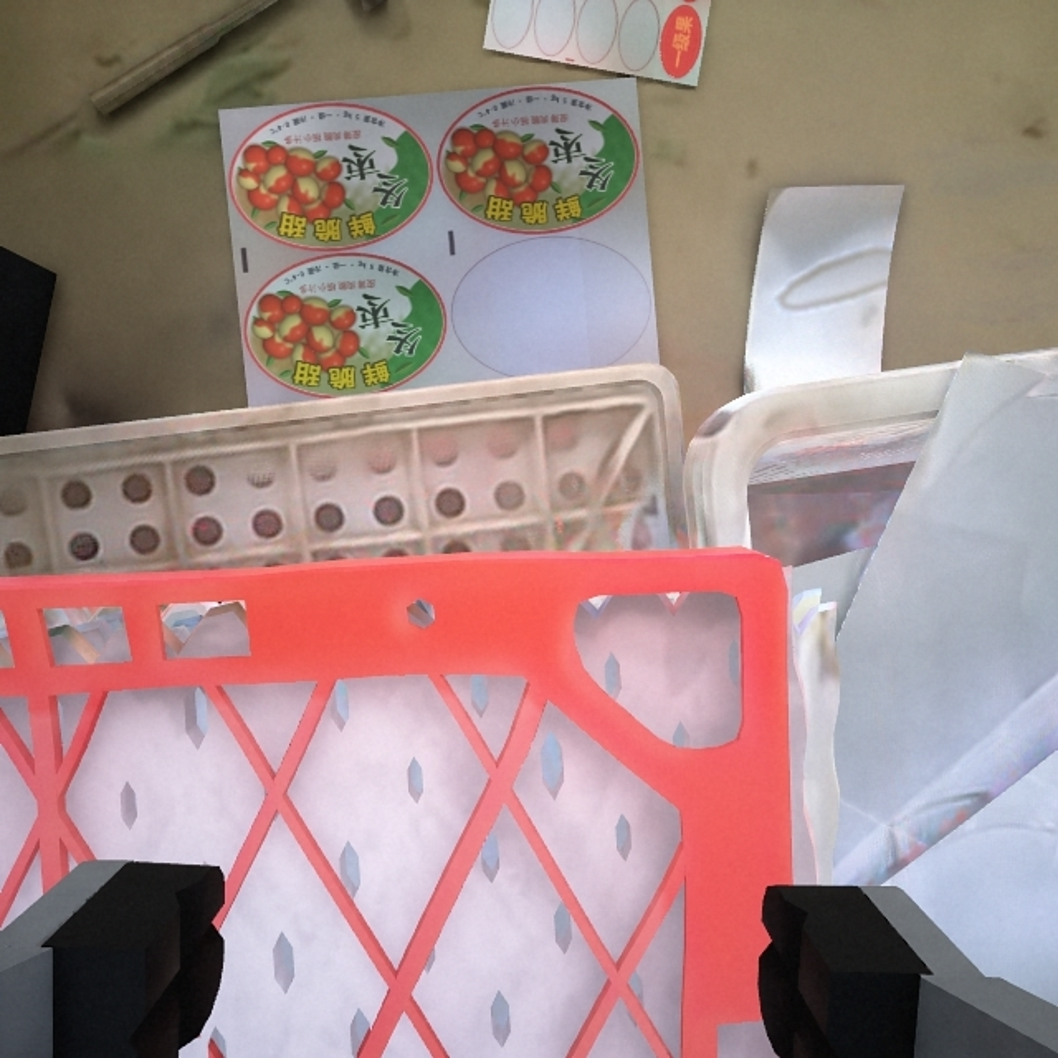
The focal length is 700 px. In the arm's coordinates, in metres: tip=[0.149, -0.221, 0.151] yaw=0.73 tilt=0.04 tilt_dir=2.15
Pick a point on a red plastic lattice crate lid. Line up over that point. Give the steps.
Red plastic lattice crate lid: pixel (303, 605)
Going straight down, the gripper lands at: (502, 756)
Gap right in the picture ≈ -0.040 m
Gap up in the picture ≈ 0.029 m
Picture right, in the arm's axes = (cos(yaw), sin(yaw)) = (cos(0.73), sin(0.73)) = (0.745, 0.667)
Picture up, in the arm's axes = (-sin(yaw), cos(yaw)) = (-0.667, 0.745)
Move = gap right × picture right + gap up × picture up = -0.040 × (0.745, 0.667) + 0.029 × (-0.667, 0.745) = (-0.049, -0.005) m
Target = tip + move = (0.149, -0.221) + (-0.049, -0.005) = (0.100, -0.226) m
Distance to move = √((-0.049)² + (-0.005)²) = 0.049 m
Lined up already (within 0.02 m)? 0.049 ≥ 0.02, so no
